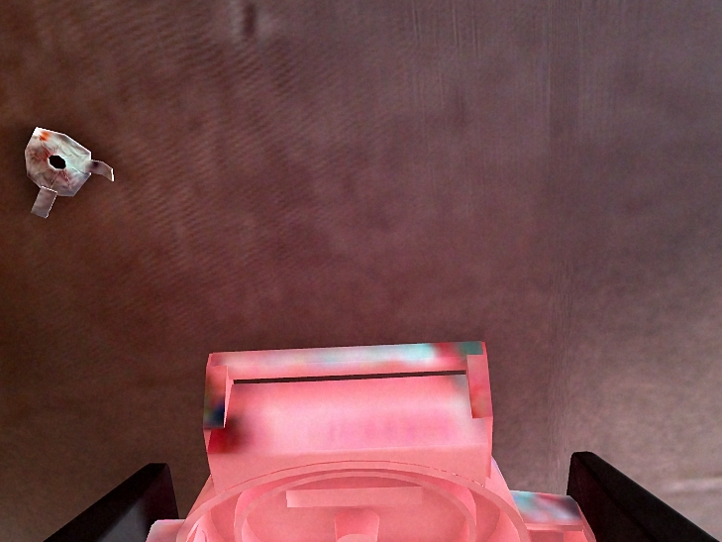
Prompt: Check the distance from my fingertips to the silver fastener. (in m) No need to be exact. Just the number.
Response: 0.06

